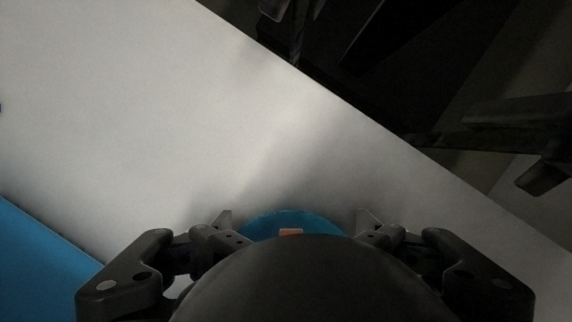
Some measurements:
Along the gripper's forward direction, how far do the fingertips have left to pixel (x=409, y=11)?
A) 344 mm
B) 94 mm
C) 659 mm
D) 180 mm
D) 180 mm
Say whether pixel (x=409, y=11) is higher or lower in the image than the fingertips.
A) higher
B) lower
A) higher
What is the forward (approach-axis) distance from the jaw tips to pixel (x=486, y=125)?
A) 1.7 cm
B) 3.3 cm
B) 3.3 cm
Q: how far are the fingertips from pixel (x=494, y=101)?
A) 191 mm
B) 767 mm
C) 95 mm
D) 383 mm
A) 191 mm
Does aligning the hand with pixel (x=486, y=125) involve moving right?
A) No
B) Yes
B) Yes
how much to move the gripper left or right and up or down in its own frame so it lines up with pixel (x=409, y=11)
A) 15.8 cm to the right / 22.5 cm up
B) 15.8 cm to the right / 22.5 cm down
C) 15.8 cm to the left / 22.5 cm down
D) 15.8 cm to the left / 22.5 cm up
A) 15.8 cm to the right / 22.5 cm up
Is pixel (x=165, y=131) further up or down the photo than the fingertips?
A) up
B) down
A) up
